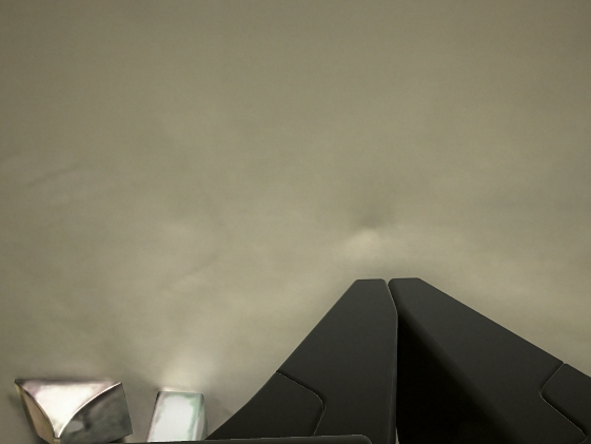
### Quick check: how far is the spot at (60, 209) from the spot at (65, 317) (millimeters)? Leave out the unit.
21

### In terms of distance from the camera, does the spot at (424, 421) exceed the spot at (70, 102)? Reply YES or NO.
NO

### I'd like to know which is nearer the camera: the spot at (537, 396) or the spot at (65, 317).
spot at (537, 396)

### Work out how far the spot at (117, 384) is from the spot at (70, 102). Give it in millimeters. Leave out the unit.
51

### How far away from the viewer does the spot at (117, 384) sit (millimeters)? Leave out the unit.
138

